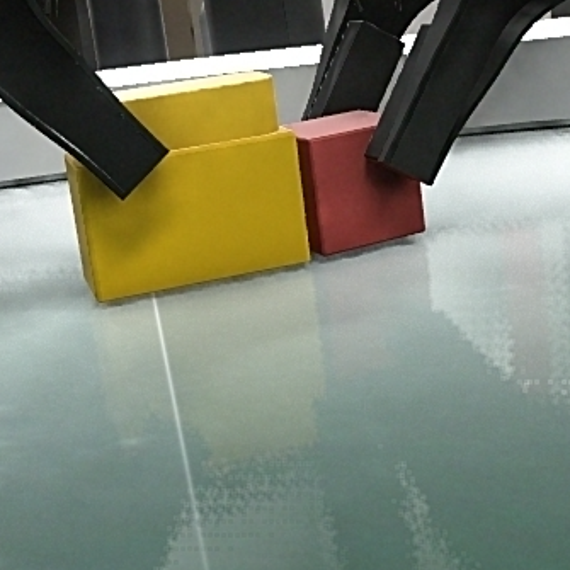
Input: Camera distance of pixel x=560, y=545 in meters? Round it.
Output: 0.19 metres.
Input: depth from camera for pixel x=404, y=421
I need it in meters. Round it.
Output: 0.24 metres.
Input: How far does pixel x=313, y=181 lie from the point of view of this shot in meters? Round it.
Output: 0.35 metres.
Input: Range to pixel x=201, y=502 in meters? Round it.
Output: 0.22 metres.
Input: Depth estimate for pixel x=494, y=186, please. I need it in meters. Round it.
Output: 0.43 metres.
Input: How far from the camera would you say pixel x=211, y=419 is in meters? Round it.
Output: 0.25 metres.
